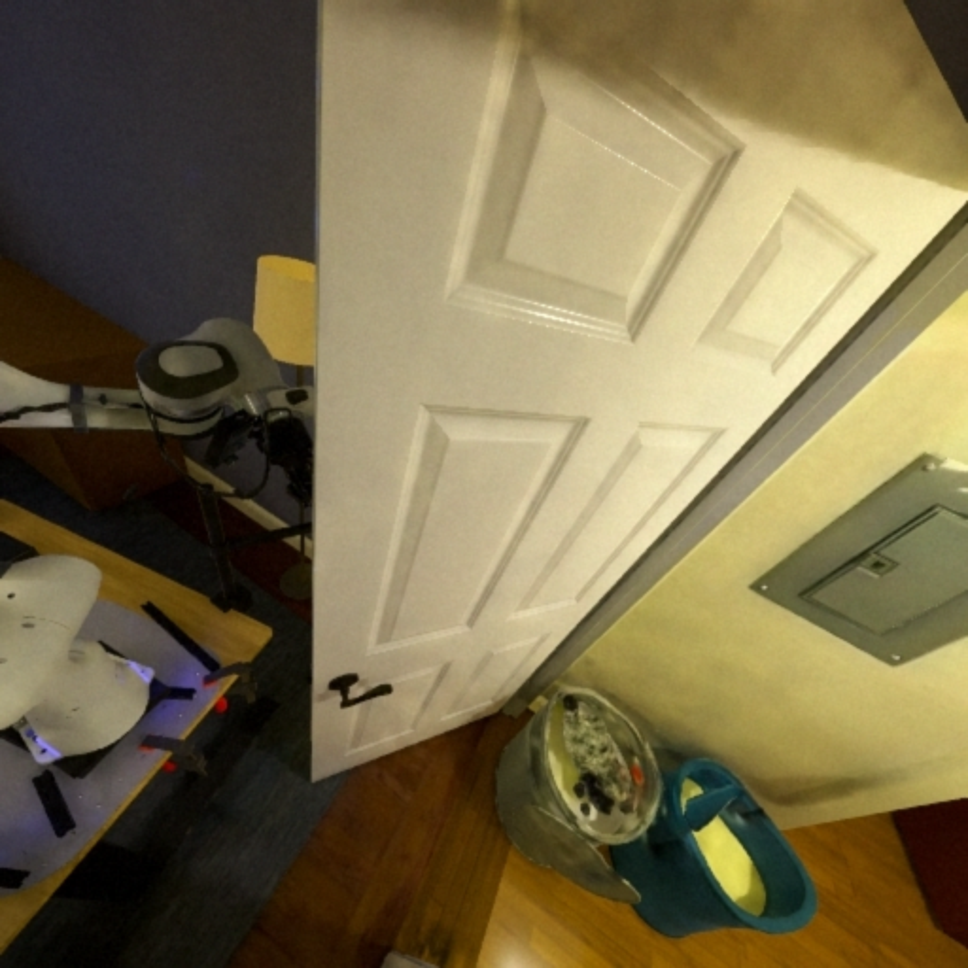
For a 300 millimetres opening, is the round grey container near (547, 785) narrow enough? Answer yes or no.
no

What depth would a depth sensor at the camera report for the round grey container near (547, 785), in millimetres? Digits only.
1167

